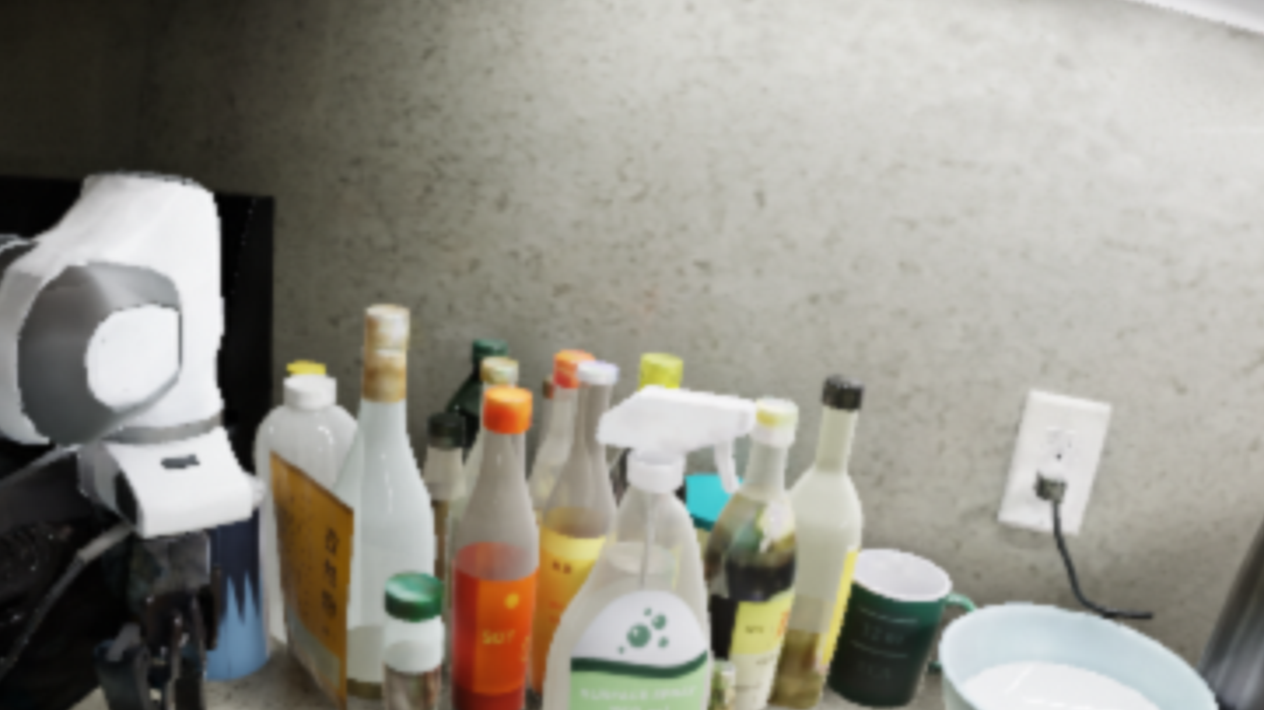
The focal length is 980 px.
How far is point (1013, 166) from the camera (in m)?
0.702
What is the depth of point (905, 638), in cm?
73.2
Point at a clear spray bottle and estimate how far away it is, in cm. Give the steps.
Position in the image: (607, 687)
Edge pixels: (554, 641), (709, 641)
Apparent span = 709 - 554 = 155 px
Physical span ~ 9.7 cm
Distance = focal length * physical span / apparent span = 980 * 9.7 / 155 = 61.3 cm
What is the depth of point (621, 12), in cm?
73.3
